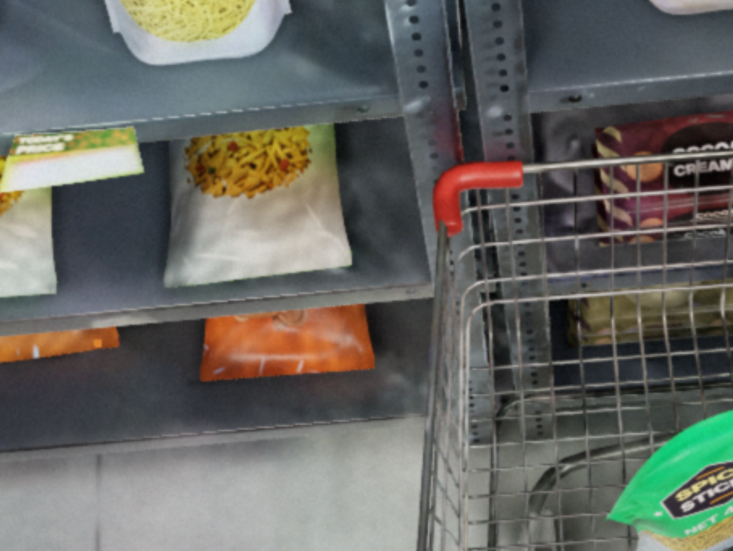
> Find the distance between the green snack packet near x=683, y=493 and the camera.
approx. 173 cm
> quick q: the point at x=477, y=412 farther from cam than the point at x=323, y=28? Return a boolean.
true
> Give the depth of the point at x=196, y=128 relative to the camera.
approx. 170 cm
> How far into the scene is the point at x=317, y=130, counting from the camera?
approx. 203 cm
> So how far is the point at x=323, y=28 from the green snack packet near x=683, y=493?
approx. 46 cm
